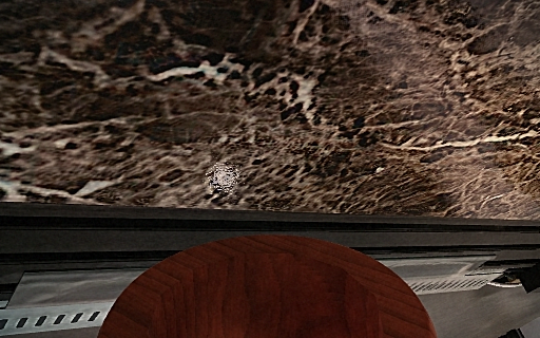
distance camera pixel [216, 226]
[m] Tell me briefly. Roughly 0.296 meters from the viewpoint.
Please tell me the depth of pixel [312, 224] as seen from the camera. [m] Tell me briefly. About 0.342 meters.
Where along the depth axis is pixel [3, 127], counting from the camera? [m] Tell me briefly. 0.186 meters.
Between pixel [150, 331] and pixel [268, 99], how far is it? [m] Tell me briefly. The distance is about 0.135 meters.
Please tell me the depth of pixel [474, 73] as seen from the camera. [m] Tell me briefly. It's roughly 0.249 meters from the lens.
What's farther from the viewpoint: pixel [150, 331] or pixel [268, 99]? Tell me briefly. Pixel [268, 99] is more distant.
Using depth, how far is pixel [3, 127] from pixel [216, 226]? [m] Tell me briefly. I get 0.132 meters.
